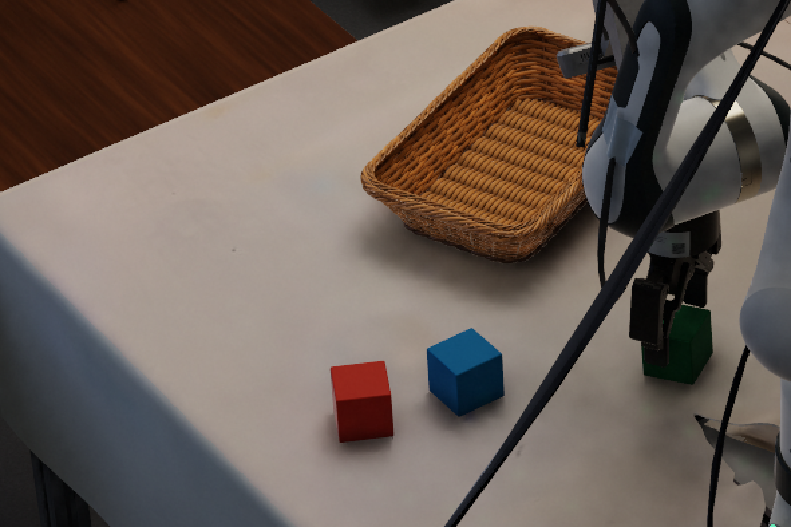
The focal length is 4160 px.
How far into the scene is the blue block at (455, 363), counting from the camera?
1. 24.2 feet
2. 12.2 feet
Answer: 2
Verify: width of the red block at (368, 413) > 0.3 feet?
1. Yes
2. No
Answer: 2
